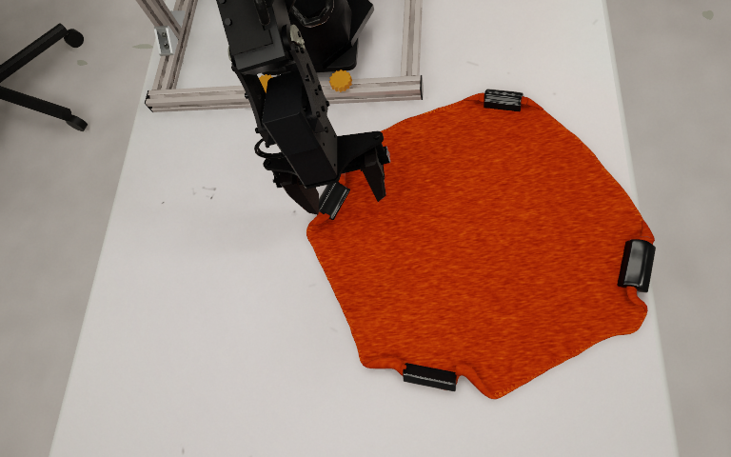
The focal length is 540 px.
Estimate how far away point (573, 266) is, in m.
0.511
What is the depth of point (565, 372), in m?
0.478
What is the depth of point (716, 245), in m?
1.209
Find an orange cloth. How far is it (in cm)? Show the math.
Position in the image: (553, 256)
Opposite edges: (342, 312), (614, 179)
Apparent size = √((614 - 342)² + (312 - 179)²) = 303 px
True size ≈ 30.3 cm
Distance = focal length · true size / apparent size = 540 · 30.3 / 303 = 54.0 cm
